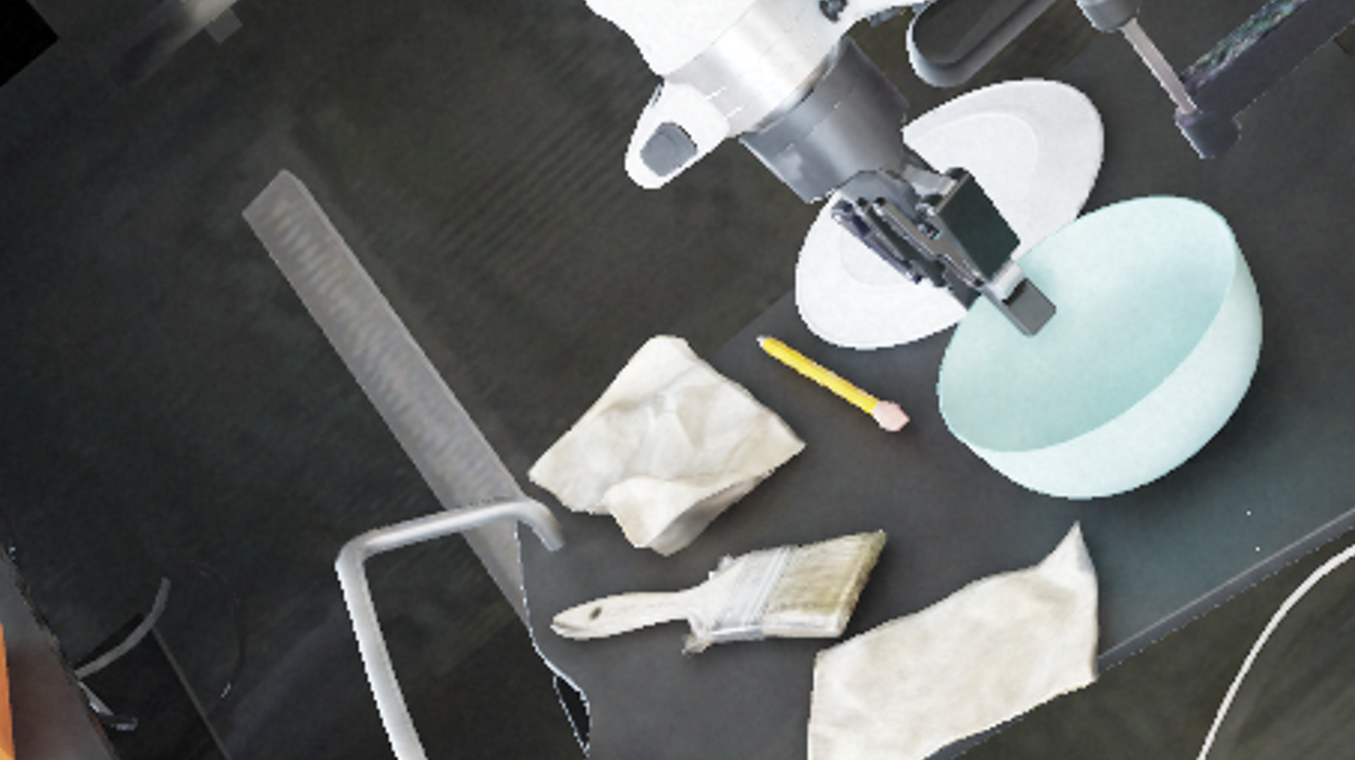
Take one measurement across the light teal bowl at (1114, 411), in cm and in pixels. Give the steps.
True size ≈ 17.2 cm
Opposite edges: (996, 466), (1232, 230)
Apparent size = √((1232 − 996)² + (466 − 230)²) = 334 px
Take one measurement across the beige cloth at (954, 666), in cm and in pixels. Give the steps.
True size ≈ 16.7 cm
Opposite edges: (807, 741), (1097, 595)
Apparent size = √((1097 − 807)² + (741 − 595)²) = 325 px
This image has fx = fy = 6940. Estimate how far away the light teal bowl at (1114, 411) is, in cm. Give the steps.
Depth = focal length × true size / apparent size = 6940 × 17.2 / 334 = 357.4 cm
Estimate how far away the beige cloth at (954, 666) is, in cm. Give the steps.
Depth = focal length × true size / apparent size = 6940 × 16.7 / 325 = 356.6 cm
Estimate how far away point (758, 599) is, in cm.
354.7
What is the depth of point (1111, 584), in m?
3.41
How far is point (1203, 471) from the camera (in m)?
3.43
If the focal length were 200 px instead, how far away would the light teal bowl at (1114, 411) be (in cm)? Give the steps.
Depth = focal length × true size / apparent size = 200 × 17.2 / 334 = 10.3 cm
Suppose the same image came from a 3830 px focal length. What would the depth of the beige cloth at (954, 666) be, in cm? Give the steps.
Depth = focal length × true size / apparent size = 3830 × 16.7 / 325 = 196.8 cm
